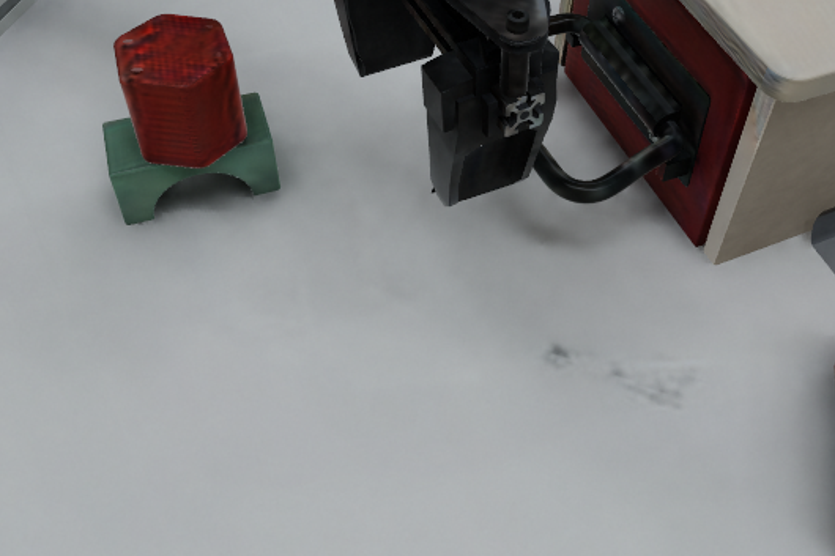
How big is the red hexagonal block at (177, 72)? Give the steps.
Real size ~ 5.8 cm
Opposite edges: (160, 14), (205, 166)
Apparent size = sqrt((205 - 160)**2 + (166 - 14)**2) = 159 px
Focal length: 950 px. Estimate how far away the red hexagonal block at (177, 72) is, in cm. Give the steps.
Depth = focal length * real size / apparent size = 950 * 5.8 / 159 = 34.7 cm
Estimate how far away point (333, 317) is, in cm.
34.6
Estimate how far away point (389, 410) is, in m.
0.322
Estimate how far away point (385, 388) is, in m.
0.327
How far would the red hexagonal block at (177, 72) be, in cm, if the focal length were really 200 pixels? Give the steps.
Depth = focal length * real size / apparent size = 200 * 5.8 / 159 = 7.3 cm
